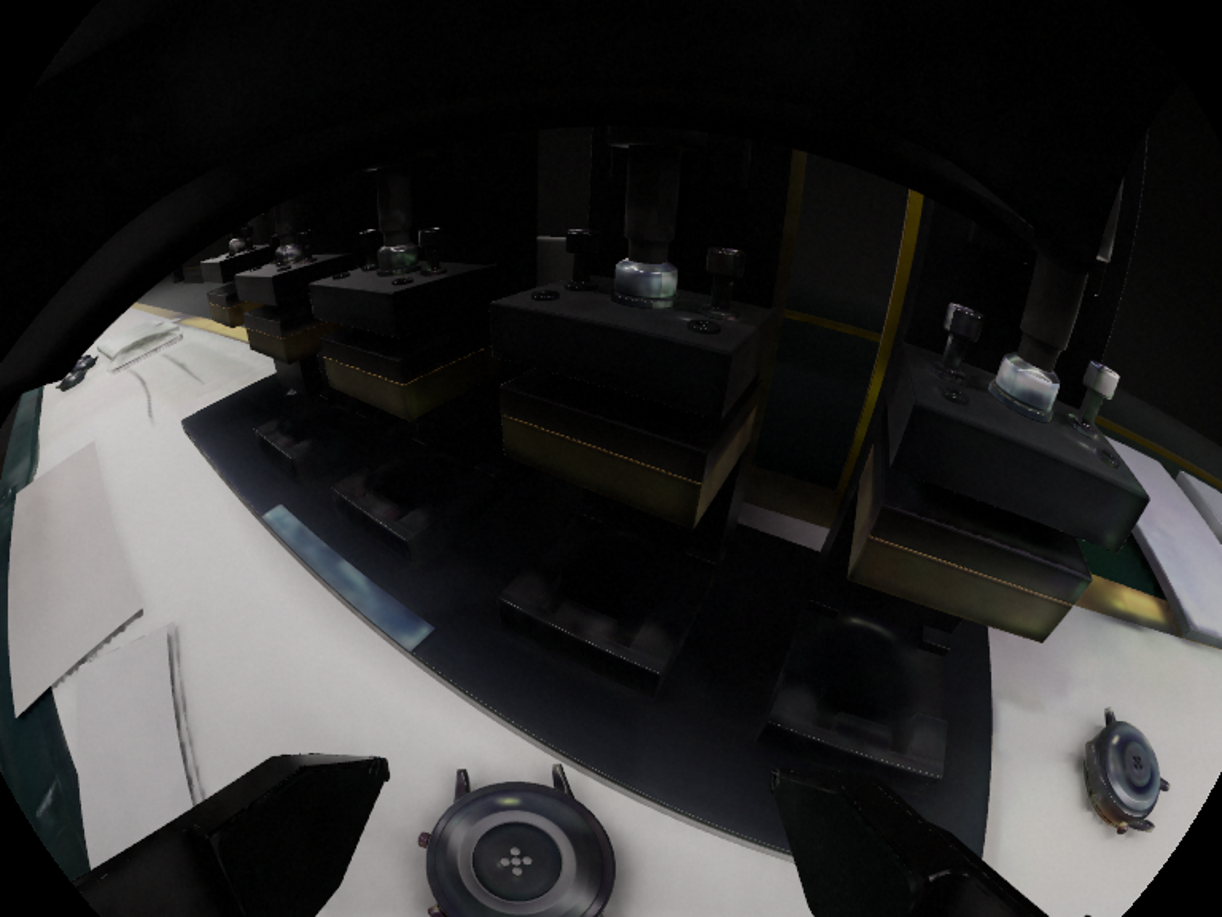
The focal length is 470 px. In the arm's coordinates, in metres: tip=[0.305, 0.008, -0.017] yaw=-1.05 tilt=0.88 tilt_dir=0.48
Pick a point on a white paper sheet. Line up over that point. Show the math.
White paper sheet: pixel (101, 597)
Spot straight below the gripper: (576, 822)
Offset right in the picture: about -0.255 m
Offset up in the picture: about 0.044 m
Picture right, in the arm's axes = (cos(yaw), sin(yaw)) = (cos(-1.05), sin(-1.05)) = (0.498, -0.867)
Picture up, in the arm's axes = (-sin(yaw), cos(yaw)) = (0.867, 0.498)
Move = offset right * picture right + offset up * picture up = -0.255 * (0.498, -0.867) + 0.044 * (0.867, 0.498) = (-0.089, 0.243) m
Goal = tip + move = (0.305, 0.008) + (-0.089, 0.243) = (0.216, 0.251) m
Length of the move = sqrt((-0.089)^2 + 0.243^2) = 0.259 m
Lined up to begin with (within 0.02 m)? 0.259 >= 0.02, so no
